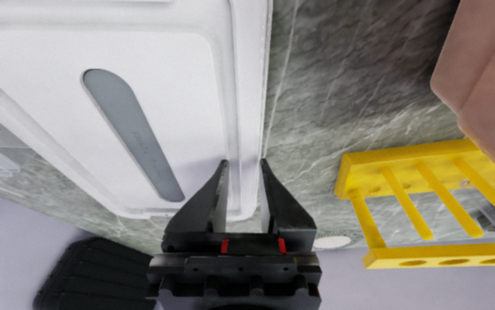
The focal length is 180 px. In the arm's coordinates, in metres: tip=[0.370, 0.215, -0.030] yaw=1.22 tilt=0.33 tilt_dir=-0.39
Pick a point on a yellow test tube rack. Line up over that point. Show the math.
Yellow test tube rack: at (417, 164)
Spot straight below the gripper: (245, 162)
Gap right in the picture ~ 0.172 m
Gap up in the picture ~ -0.003 m
Picture right, in the arm's axes = (cos(yaw), sin(yaw)) = (cos(1.22), sin(1.22)) = (0.344, 0.939)
Picture up, in the arm's axes = (-sin(yaw), cos(yaw)) = (-0.939, 0.344)
Move = gap right * picture right + gap up * picture up = 0.172 * (0.344, 0.939) + (-0.003) * (-0.939, 0.344) = (0.062, 0.160) m
Target = tip + move = (0.370, 0.215) + (0.062, 0.160) = (0.432, 0.375) m
Length of the move = sqrt(0.062**2 + 0.160**2) = 0.172 m
Lined up before moving (within 0.02 m)? 0.172 >= 0.02, so no
